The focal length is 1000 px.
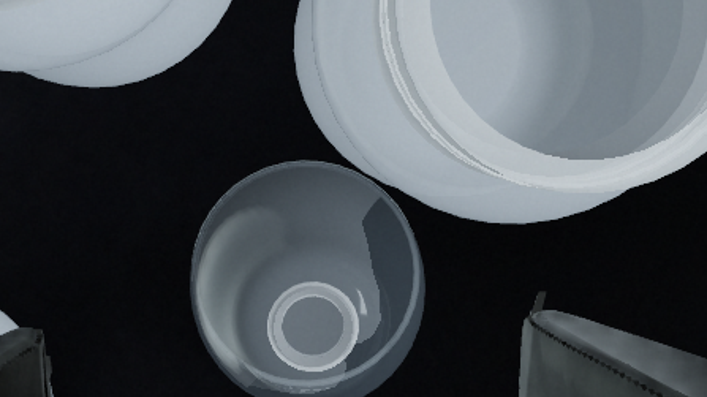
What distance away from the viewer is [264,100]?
194 mm

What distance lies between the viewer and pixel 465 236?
19.9cm

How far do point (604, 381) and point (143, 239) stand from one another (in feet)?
0.439

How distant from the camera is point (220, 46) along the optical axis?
0.630ft

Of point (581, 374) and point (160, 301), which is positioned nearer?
point (581, 374)

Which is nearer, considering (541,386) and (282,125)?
(541,386)

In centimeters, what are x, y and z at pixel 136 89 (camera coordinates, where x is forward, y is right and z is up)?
(19.2, -4.2, 2.1)

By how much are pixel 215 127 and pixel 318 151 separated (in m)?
0.020

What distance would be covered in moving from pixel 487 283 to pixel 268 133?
0.173ft

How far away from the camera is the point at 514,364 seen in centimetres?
20.3

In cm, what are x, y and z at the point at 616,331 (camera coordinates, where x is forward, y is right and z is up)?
(8.7, 2.2, -1.1)

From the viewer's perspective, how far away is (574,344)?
83mm

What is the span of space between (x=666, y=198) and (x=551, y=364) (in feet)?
0.401

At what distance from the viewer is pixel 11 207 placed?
192 mm

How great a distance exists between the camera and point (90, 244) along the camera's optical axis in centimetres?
19.4

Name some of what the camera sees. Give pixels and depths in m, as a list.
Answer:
- clear dome cap (334, 234): 0.158 m

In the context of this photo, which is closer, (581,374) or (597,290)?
(581,374)

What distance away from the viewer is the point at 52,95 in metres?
0.191
